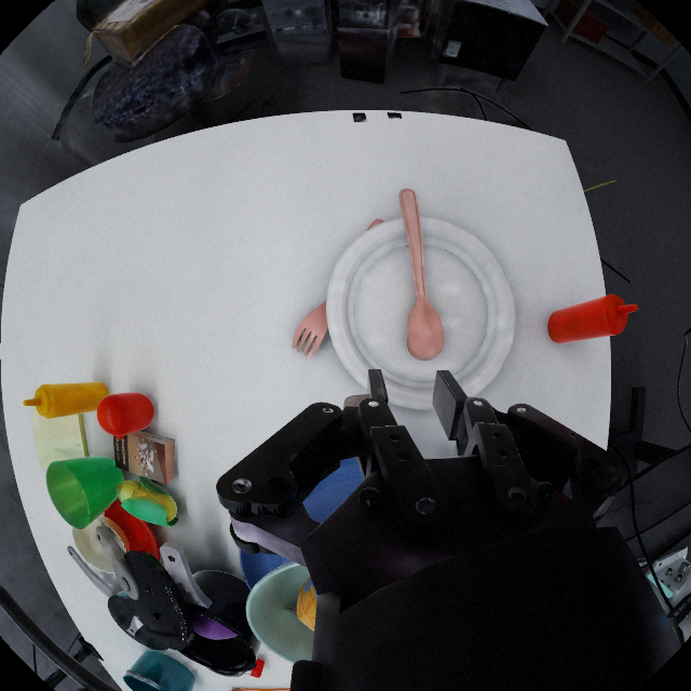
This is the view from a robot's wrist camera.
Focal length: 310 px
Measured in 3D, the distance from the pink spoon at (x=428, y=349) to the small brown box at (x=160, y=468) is 29.0 cm.
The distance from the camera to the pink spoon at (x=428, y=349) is 26.9 cm.
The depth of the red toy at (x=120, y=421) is 22.9 cm.
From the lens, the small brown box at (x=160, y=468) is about 26.3 cm away.
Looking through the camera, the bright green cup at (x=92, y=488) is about 21.6 cm away.
